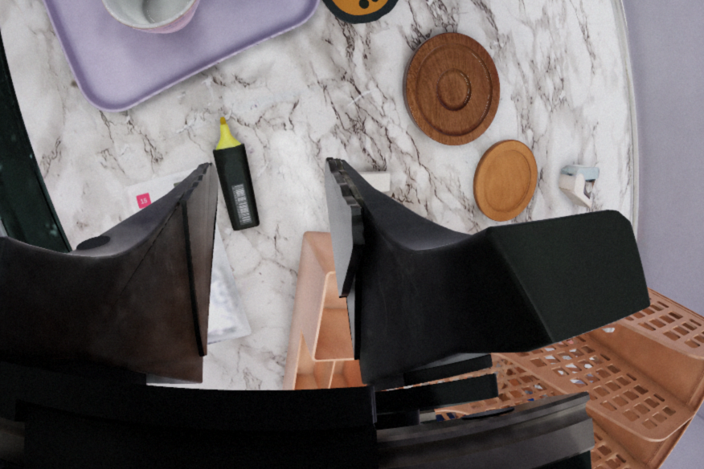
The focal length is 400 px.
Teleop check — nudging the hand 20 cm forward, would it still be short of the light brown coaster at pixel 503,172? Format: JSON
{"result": false}
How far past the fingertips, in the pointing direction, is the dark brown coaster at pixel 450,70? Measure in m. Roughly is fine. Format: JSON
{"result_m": 0.19}
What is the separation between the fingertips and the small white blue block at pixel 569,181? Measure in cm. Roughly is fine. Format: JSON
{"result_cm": 42}
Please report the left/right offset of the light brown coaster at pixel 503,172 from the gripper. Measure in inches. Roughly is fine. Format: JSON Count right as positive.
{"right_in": 9}
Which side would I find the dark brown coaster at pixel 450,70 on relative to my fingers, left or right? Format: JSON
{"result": "right"}
